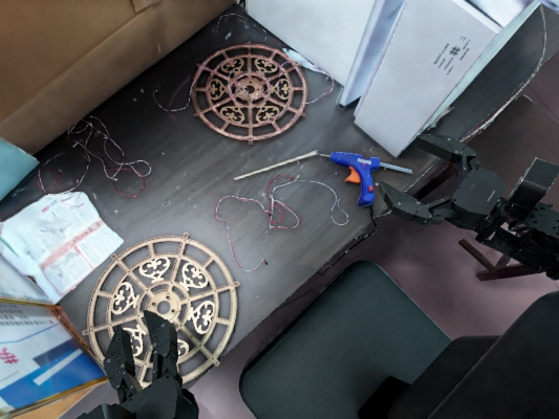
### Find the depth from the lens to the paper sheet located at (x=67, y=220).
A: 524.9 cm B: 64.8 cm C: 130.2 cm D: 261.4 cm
B

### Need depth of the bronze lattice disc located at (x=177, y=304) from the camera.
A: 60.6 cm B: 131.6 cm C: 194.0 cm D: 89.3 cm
A

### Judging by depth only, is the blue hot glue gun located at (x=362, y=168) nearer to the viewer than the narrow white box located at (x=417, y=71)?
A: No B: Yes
A

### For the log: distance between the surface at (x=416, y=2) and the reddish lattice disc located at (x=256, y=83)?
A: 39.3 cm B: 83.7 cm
A

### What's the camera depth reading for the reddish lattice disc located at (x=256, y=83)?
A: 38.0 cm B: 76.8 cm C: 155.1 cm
B

